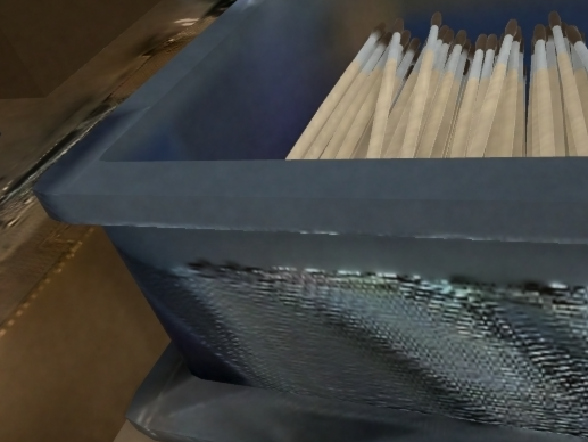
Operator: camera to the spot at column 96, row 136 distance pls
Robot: Roughly 0.182 metres.
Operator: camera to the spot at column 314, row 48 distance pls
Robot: Roughly 0.271 metres.
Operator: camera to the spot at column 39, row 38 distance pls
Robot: Roughly 0.326 metres.
